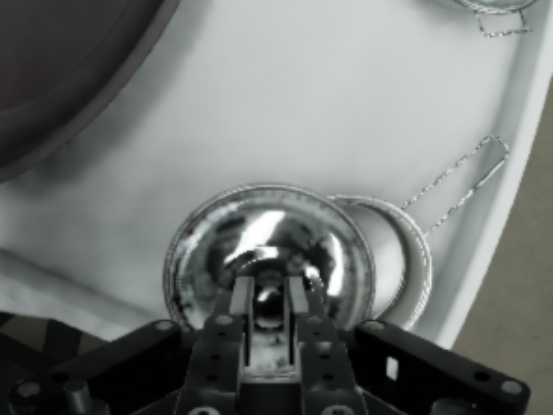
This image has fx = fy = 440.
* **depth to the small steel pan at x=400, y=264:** 10.1 inches
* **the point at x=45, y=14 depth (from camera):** 8.6 inches
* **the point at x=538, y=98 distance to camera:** 8.4 inches
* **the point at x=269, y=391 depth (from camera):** 3.9 inches
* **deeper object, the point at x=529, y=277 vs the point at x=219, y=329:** the point at x=529, y=277
